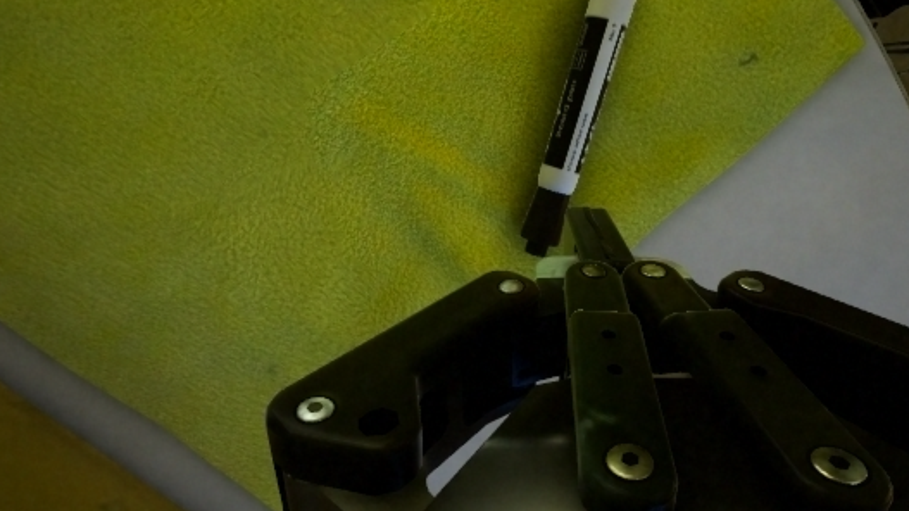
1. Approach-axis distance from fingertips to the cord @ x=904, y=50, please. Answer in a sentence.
Projected onto the approach axis, the distance from the fingertips to the cord @ x=904, y=50 comes to 269 mm.
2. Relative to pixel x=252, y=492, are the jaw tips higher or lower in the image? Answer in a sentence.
In the image, the jaw tips appear higher than pixel x=252, y=492.
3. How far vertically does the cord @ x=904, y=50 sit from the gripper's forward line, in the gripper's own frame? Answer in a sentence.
According to the wrist camera, the cord @ x=904, y=50 sits relative to the claw's center line at 16 mm up.
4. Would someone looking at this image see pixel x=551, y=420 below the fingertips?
Yes.
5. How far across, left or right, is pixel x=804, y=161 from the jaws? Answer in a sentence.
To line the gripper up with pixel x=804, y=161, it needs to move 129 mm right.
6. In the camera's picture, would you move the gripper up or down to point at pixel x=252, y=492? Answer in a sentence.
In the camera picture, the jaws need to travel toward pixel x=252, y=492 by going down.
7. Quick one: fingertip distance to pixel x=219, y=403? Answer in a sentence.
From the fingertips, the distance to pixel x=219, y=403 comes to 204 mm.
